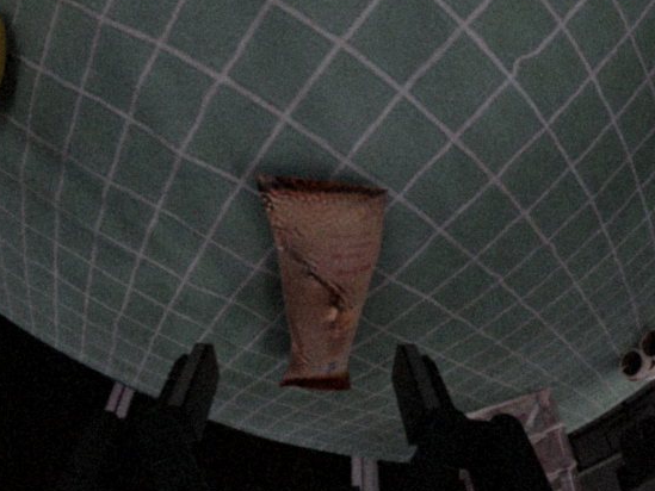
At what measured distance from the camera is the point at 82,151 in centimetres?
16.0

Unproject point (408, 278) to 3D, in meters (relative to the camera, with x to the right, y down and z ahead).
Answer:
(0.057, 0.023, 0.224)

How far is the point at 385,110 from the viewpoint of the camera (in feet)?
0.511

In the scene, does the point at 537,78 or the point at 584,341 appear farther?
the point at 584,341

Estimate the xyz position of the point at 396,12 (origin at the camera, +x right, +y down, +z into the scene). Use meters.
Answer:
(0.034, -0.109, 0.124)

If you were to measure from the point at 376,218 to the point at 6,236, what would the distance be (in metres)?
0.332

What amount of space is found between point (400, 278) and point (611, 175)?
0.181 metres

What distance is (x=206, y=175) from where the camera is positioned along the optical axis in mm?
176

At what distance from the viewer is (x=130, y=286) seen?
23.7 centimetres

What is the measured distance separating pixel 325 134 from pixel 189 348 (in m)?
0.245

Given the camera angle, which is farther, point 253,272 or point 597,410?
point 597,410

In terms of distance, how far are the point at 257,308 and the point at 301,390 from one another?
0.145m

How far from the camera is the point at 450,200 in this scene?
0.189 m

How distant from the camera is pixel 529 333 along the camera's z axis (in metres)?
0.276

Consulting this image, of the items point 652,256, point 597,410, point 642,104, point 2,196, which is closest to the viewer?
point 642,104

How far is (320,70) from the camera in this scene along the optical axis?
0.141 metres

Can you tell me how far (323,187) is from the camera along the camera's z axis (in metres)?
0.160
